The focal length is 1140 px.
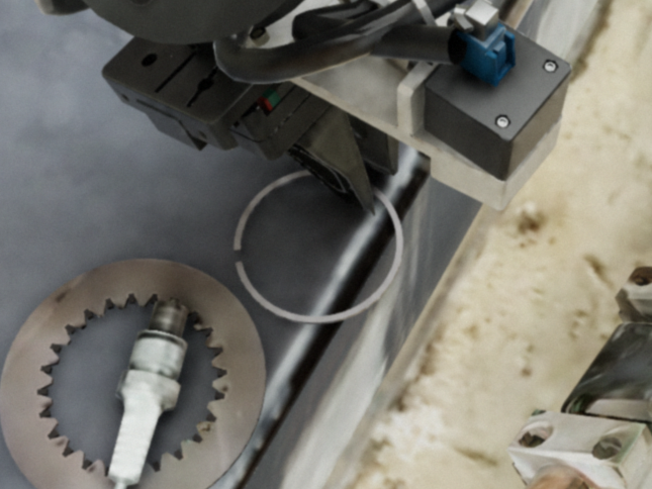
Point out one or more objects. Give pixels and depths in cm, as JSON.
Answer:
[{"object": "spark plug", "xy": [148, 365], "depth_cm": 40.2}, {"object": "clutch plate", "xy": [82, 476], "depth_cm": 40.3}, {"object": "metal piston ring", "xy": [397, 254], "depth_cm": 42.6}]

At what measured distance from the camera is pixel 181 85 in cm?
35.2

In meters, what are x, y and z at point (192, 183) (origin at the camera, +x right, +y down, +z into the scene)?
(-0.052, -0.024, 0.449)

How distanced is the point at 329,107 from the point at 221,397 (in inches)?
4.54

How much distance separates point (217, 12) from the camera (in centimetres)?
25.6

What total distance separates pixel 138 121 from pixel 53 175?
40 millimetres

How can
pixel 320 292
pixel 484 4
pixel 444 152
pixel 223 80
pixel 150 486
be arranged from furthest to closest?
pixel 320 292 → pixel 150 486 → pixel 223 80 → pixel 444 152 → pixel 484 4

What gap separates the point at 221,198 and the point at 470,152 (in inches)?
6.10

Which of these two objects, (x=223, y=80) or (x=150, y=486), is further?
(x=150, y=486)

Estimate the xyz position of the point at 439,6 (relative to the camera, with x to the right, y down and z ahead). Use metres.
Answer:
(0.029, -0.061, 0.292)

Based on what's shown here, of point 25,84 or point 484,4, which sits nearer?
point 484,4

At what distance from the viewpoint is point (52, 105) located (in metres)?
0.469

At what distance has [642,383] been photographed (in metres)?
0.469

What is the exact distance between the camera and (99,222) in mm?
445

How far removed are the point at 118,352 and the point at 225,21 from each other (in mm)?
196

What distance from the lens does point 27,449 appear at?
0.409 meters

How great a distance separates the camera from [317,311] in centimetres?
42.3

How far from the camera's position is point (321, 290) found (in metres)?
0.426
